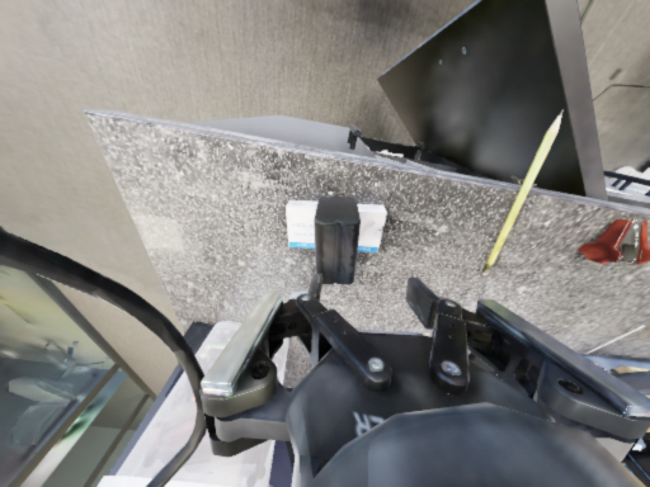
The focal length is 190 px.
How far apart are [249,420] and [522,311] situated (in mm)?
442

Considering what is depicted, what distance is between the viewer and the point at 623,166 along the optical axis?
3.171 ft

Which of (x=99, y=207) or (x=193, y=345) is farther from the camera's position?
(x=99, y=207)

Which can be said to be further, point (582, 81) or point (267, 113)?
point (267, 113)

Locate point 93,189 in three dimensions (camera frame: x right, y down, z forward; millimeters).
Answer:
(-1390, -324, 1169)

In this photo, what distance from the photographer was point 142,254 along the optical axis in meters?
1.443

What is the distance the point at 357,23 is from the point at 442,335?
1.091m

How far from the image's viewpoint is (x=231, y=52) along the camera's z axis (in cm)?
79.8

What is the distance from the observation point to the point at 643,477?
0.493m

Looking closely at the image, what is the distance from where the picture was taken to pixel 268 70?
824 mm

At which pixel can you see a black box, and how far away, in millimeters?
(335, 233), 163 millimeters

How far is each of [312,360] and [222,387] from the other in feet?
0.169

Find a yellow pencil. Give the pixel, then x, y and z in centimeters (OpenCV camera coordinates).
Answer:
(545, 150), at (20.8, -8.8, 18.4)

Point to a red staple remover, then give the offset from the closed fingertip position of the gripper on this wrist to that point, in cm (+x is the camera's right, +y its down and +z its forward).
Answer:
[612, 249], offset (29.5, -2.6, 5.3)

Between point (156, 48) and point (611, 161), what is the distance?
2.141 meters

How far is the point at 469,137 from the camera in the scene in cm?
41.7

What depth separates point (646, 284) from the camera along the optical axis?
10.99 inches

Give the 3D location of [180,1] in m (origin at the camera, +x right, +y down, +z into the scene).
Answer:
(-0.537, -0.901, 0.726)

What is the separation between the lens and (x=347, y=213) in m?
0.169

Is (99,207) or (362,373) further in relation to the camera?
(99,207)
